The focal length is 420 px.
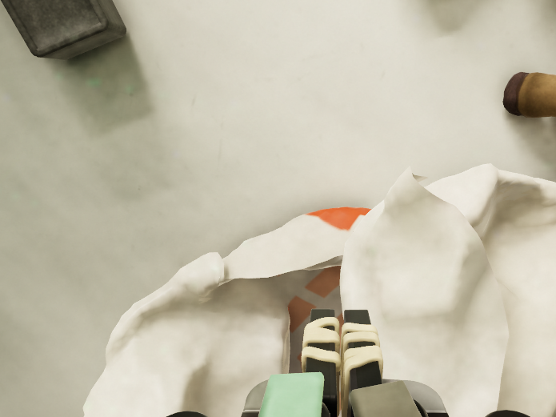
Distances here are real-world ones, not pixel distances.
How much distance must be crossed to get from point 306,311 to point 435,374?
0.163m

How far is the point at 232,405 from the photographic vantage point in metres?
0.277

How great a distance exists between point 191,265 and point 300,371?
0.146 m

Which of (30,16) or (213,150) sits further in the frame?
(213,150)

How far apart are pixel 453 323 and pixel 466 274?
2.2 cm

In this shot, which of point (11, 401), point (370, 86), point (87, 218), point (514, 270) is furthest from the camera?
point (11, 401)

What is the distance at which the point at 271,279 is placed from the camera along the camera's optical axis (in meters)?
0.315

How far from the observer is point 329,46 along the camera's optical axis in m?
0.286

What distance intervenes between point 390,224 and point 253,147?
0.457 feet

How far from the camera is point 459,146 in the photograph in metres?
0.303

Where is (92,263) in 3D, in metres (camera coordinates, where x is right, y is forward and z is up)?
(-0.137, 0.333, -0.041)

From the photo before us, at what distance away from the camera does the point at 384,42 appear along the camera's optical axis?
11.18 inches

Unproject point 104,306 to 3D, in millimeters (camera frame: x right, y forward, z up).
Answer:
(-133, 342, -76)

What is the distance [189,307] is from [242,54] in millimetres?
174

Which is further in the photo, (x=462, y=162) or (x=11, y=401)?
(x=11, y=401)

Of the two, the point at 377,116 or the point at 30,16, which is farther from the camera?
the point at 377,116

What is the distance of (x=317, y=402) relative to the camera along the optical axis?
0.067m

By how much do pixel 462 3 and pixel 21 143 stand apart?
0.315 meters

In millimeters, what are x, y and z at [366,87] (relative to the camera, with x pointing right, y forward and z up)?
(63, 292, 85)

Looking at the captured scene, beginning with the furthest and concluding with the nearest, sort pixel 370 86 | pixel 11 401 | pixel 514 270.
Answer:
pixel 11 401, pixel 370 86, pixel 514 270

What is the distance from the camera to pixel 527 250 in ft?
0.836

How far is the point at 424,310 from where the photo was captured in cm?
17.6

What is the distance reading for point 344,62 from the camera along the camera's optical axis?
0.945ft
